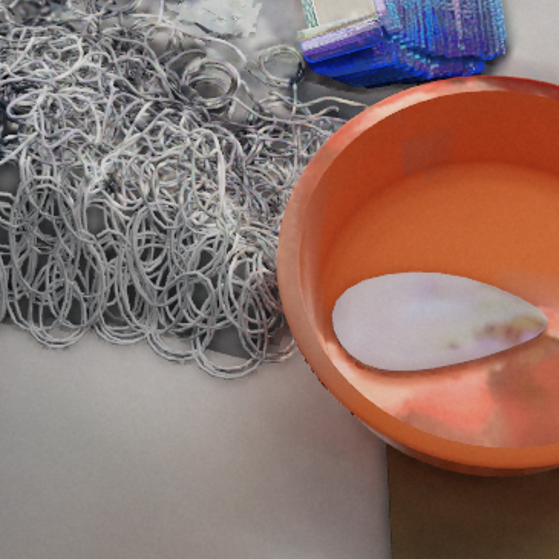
Find the real distance, not the image one, between the point at (323, 146) and the orange plastic basin at pixel (526, 222). I need it in cm.

20 centimeters

Find the real distance, not the image one, between the point at (339, 395) and the point at (431, 461). I need it in cm.

11 centimeters

Find the real distance, not the image one, between the point at (438, 285) and the point at (549, 91). I need it in cm.

18 centimeters

Find the real distance, not the image one, between the point at (480, 262) and the point at (138, 22). I need it in cm.

38 centimeters

Tell me how far into the scene the orange plastic basin at pixel (526, 222) sits, measured from the camera. I need it in cm.

223 centimeters

What's the distance to the point at (431, 461) from the camera position (cm)?

210 centimeters

